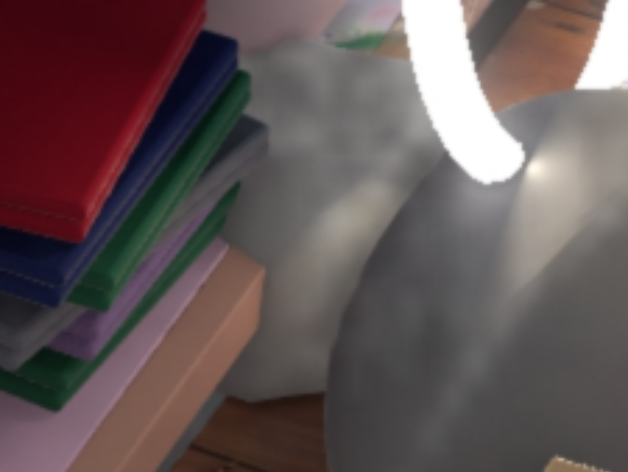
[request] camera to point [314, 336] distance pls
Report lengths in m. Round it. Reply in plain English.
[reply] Looks like 4.4m.
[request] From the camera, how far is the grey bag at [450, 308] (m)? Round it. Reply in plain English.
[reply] Close to 4.2m.
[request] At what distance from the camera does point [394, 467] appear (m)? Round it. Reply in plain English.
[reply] The camera is 4.2m from point [394, 467].
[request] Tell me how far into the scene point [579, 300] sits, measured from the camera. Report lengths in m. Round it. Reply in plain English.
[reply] About 4.2m.
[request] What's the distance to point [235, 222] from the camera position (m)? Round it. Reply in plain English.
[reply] 4.3m or so.
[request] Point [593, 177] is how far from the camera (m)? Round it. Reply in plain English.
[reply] It's roughly 4.3m from the lens.
